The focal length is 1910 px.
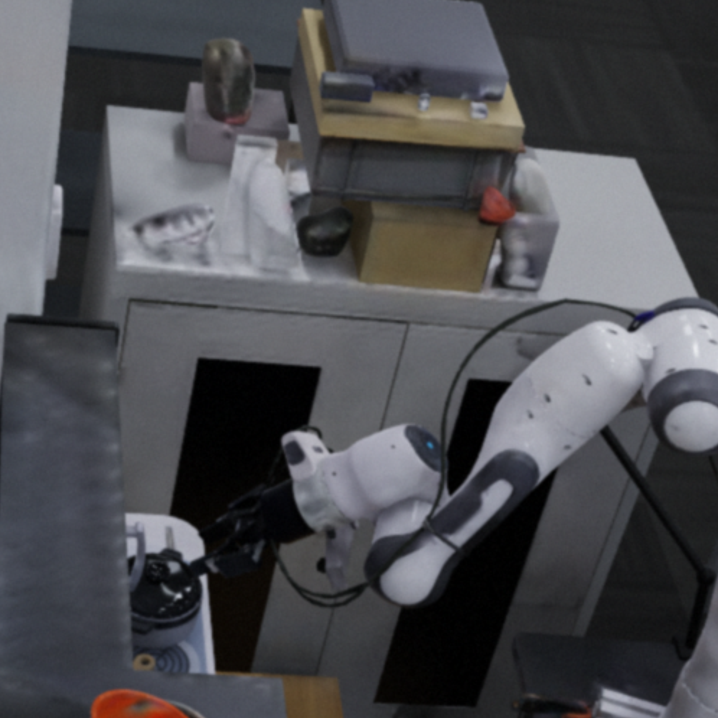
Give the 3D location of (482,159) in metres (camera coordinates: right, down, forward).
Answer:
(0.178, -0.289, 2.786)

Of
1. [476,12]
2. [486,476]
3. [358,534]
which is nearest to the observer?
[486,476]

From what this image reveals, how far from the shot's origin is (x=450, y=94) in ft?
9.054

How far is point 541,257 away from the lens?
2.871 metres

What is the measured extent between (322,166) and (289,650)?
3.138 feet

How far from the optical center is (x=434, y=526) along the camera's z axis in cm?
222.8

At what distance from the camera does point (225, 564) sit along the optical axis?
7.741 feet

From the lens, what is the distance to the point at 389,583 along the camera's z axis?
2.253 meters

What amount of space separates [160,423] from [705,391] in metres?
1.096

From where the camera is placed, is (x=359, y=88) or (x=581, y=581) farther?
(x=581, y=581)

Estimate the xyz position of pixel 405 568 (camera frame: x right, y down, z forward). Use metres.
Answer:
(0.055, 0.247, 2.244)

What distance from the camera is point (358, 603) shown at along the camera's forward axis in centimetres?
325.4

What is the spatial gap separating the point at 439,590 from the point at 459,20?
982 mm

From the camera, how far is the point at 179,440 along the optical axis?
9.783ft

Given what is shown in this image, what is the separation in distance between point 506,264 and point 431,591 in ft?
2.467

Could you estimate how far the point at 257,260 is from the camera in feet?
9.231

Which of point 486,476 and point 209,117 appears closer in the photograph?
point 486,476
